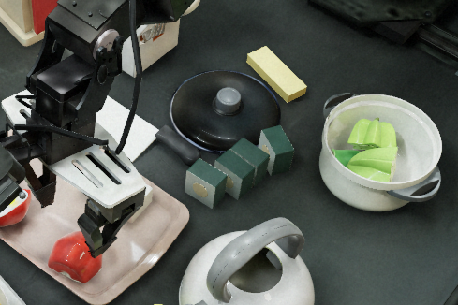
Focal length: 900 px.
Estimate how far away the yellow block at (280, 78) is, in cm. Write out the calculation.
Actual size: about 7.8 cm
Edge pixels: (253, 51), (299, 97)
Apparent size = sqrt((299 - 253)^2 + (97 - 51)^2) = 65 px
Distance from the camera = focal length * actual size / apparent size = 900 * 7.8 / 65 = 108.0 cm
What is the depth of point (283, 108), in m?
1.000
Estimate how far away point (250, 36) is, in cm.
106.8
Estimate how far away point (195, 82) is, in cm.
100.7
